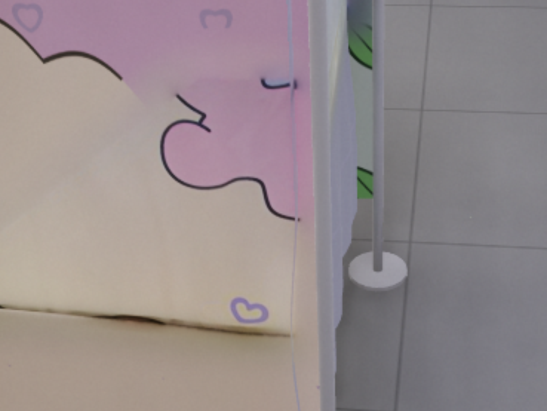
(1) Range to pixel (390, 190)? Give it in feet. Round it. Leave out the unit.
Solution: 12
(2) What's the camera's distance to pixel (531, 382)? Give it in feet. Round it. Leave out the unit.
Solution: 10
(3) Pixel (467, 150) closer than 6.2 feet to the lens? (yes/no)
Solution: No
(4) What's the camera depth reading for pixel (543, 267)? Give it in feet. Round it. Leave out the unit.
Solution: 11
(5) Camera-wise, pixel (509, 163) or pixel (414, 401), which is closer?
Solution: pixel (414, 401)
